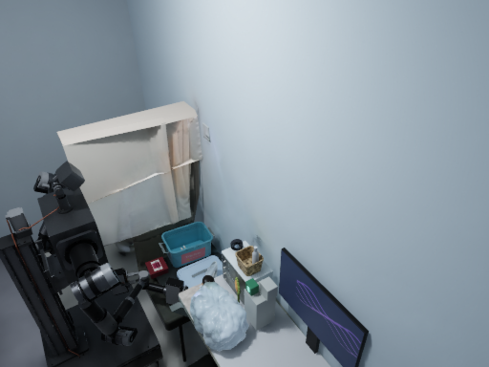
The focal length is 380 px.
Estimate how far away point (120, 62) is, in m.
2.831
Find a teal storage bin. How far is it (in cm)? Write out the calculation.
Position in the image: (191, 237)
Opposite edges: (163, 252), (214, 235)
Size in the image = √((214 − 163)² + (252 − 235)²) = 54 px
True size ≈ 31.2 cm
Distance from the camera = focal length × true size / size in the image = 380 × 31.2 / 54 = 219.6 cm
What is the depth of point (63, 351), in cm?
197.4
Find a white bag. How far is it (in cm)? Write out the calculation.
Position in the image: (217, 324)
Opposite edges: (197, 291), (237, 343)
Size in the image = √((237 − 197)² + (343 − 291)²) = 66 px
True size ≈ 27.5 cm
Distance from the camera = focal length × true size / size in the image = 380 × 27.5 / 66 = 158.3 cm
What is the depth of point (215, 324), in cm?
153.9
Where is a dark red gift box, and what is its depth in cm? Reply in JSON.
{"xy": [154, 269], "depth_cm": 217.0}
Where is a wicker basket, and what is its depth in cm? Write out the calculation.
Position in the image: (241, 254)
Opposite edges: (244, 248), (256, 273)
Size in the image = √((256 − 244)² + (273 − 248)²) = 28 px
True size ≈ 12.4 cm
Distance from the camera = focal length × true size / size in the image = 380 × 12.4 / 28 = 168.3 cm
